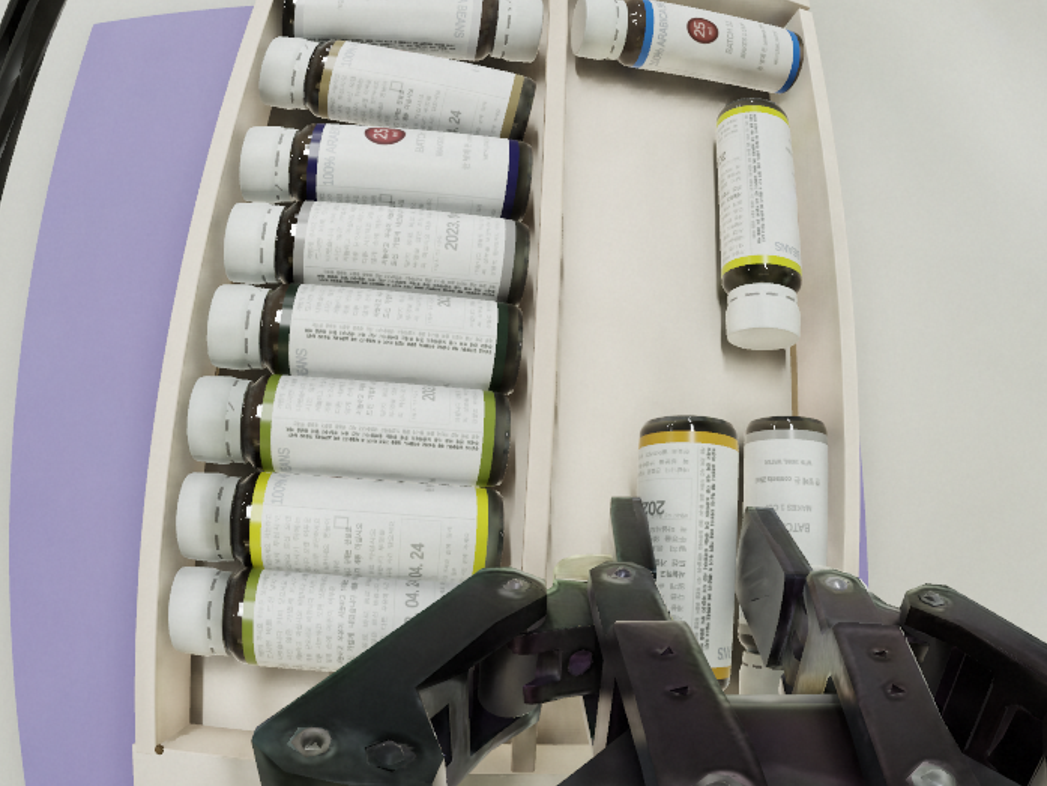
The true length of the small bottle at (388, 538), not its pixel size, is 0.063 m.
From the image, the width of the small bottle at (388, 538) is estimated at 0.023 m.
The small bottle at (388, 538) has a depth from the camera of 0.164 m.
